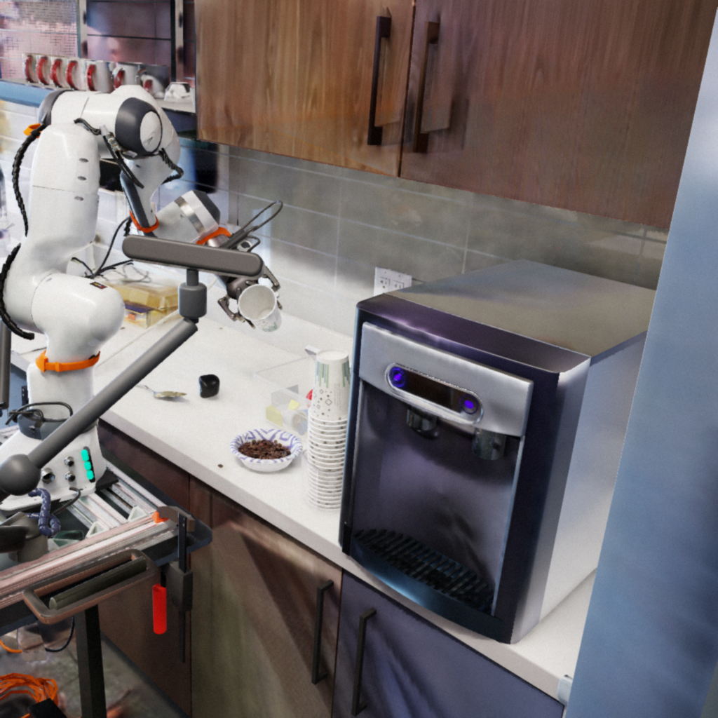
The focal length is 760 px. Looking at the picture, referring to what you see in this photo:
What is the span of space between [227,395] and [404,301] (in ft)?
2.697

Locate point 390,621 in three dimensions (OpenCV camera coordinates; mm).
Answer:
(55, 449, 1294)

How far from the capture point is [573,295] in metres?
1.309

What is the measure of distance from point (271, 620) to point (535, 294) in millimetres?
839

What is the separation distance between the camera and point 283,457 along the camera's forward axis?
1.581 metres

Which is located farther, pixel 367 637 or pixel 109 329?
pixel 367 637

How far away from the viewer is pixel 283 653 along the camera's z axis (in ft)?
5.048

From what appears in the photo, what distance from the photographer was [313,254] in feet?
6.796

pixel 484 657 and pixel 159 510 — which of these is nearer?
pixel 484 657

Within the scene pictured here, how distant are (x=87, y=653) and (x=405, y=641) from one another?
699mm

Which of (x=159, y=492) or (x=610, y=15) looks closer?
(x=610, y=15)

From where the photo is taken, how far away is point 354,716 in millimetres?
1423

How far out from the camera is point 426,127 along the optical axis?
131.4cm

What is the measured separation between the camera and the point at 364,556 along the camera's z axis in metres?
1.263

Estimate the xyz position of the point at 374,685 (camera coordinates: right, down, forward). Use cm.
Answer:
(2.8, 58.7, 136.1)

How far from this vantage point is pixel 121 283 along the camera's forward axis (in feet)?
7.819

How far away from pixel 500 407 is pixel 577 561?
376 millimetres
